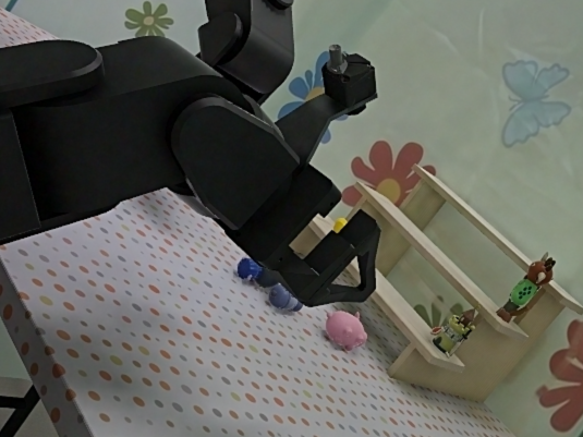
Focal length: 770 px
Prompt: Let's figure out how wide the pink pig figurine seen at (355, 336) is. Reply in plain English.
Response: The span of the pink pig figurine seen at (355, 336) from edge to edge is 3.7 cm.

